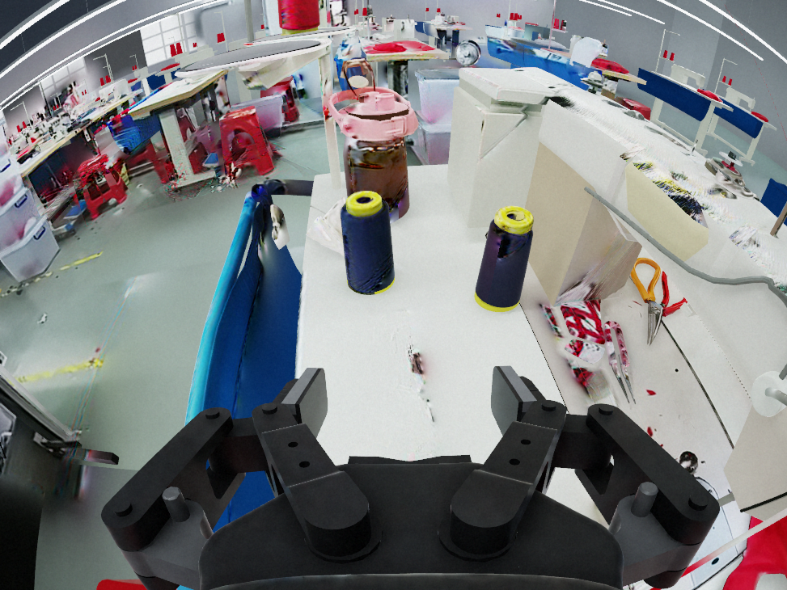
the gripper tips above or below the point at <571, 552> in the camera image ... Above.
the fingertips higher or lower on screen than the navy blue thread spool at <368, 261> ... Lower.
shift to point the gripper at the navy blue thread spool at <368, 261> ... Left: 40 mm; up: 37 mm.
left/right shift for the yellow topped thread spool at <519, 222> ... Right: 99 mm.
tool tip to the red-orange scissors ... 384 mm.
